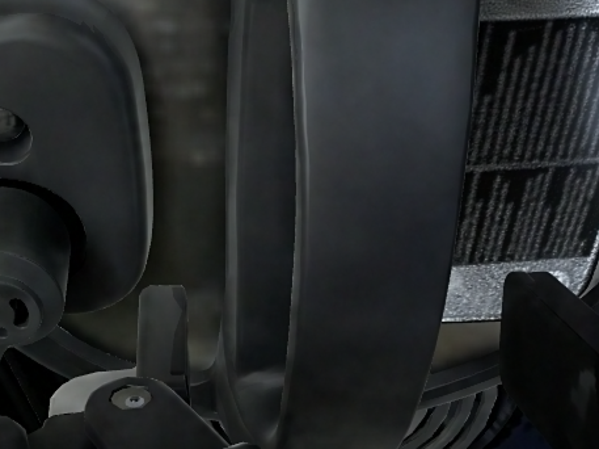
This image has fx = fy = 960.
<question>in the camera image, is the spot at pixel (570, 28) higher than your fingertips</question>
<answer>yes</answer>
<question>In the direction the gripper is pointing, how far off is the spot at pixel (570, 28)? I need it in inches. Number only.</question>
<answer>1.5</answer>
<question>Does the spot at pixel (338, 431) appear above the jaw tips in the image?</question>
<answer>no</answer>
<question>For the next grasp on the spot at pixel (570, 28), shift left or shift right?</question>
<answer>right</answer>
